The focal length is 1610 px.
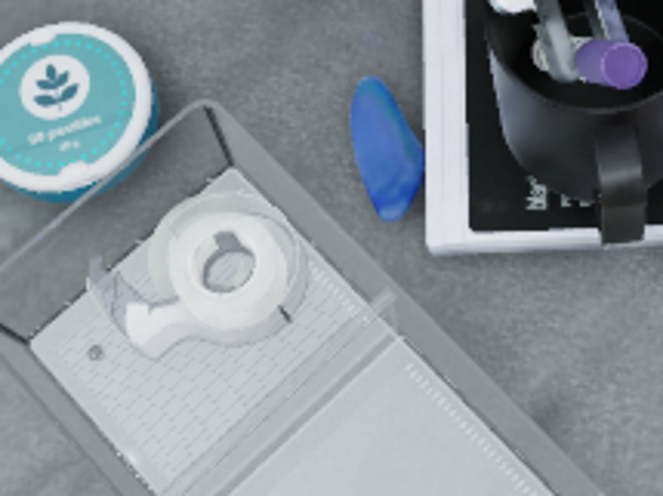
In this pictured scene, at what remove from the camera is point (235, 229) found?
2.104ft

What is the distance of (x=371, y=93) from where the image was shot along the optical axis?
69.3cm

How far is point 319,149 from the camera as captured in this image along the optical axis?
69.5cm

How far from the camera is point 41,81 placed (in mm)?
703

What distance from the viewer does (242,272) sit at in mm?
658

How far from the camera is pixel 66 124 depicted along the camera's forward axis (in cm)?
69.4

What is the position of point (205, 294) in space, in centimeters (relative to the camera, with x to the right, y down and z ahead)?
(-4.9, 1.8, 63.5)

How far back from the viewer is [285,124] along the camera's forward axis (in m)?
0.701

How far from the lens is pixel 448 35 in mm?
686

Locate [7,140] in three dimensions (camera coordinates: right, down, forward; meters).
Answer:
(-0.137, -0.046, 0.696)

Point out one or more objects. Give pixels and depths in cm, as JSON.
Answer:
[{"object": "teal round tin", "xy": [60, 87], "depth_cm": 70.0}, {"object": "tape roll", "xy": [288, 260], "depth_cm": 65.5}]
